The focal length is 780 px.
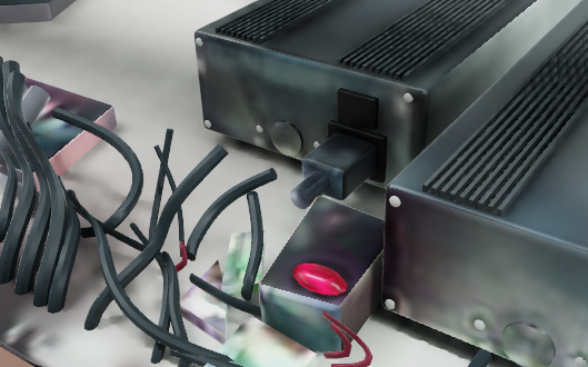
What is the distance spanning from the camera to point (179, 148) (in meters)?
0.405

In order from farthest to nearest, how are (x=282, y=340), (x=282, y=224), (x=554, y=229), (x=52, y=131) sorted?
1. (x=52, y=131)
2. (x=282, y=224)
3. (x=282, y=340)
4. (x=554, y=229)

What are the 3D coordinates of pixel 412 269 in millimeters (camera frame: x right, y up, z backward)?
(41, -30, -265)

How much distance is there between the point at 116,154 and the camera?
40.2 centimetres

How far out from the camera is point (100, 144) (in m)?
0.411

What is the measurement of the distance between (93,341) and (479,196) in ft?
0.490

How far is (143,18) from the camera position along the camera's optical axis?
563mm

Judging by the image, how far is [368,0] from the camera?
0.405 m

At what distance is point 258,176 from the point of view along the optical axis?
30.1 centimetres

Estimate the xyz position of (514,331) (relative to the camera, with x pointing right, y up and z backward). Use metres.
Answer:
(0.071, -0.048, -0.249)

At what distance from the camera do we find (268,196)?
0.365 m

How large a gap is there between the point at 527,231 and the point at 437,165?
0.044 meters

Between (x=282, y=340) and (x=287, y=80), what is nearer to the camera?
(x=282, y=340)

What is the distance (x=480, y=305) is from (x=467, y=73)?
129 mm

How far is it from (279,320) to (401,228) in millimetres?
56

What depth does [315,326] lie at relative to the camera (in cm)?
27.0

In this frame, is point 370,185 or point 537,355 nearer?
point 537,355

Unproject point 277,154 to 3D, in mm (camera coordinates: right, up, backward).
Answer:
(-8, 15, -397)

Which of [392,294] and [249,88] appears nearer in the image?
[392,294]

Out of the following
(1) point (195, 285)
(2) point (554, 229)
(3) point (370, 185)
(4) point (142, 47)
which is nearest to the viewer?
(2) point (554, 229)

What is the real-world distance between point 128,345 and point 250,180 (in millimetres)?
76

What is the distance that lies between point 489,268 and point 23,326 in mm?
174

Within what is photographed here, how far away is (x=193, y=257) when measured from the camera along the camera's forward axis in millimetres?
299
